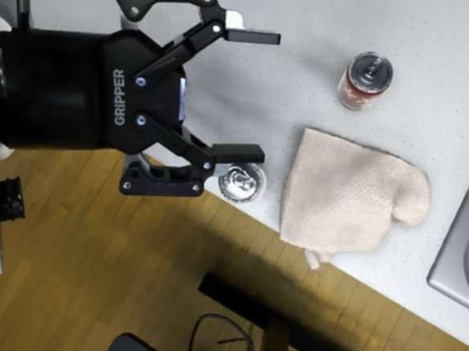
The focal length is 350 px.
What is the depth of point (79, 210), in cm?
144.7
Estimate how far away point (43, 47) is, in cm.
19.4
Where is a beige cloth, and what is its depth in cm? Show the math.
Pixel: (350, 211)
Endpoints: (337, 253), (372, 150)
Size in pixels = √((372 - 337)² + (253 - 150)²) = 109 px
Physical size ≈ 14.9 cm
Depth = focal length × physical size / size in pixels = 350 × 14.9 / 109 = 47.8 cm
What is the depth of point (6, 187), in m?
0.159
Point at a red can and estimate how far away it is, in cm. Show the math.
Pixel: (366, 68)
Endpoints: (348, 65), (379, 96)
Size in pixels = √((379 - 348)² + (96 - 65)²) = 44 px
Physical size ≈ 5.8 cm
Depth = focal length × physical size / size in pixels = 350 × 5.8 / 44 = 46.1 cm
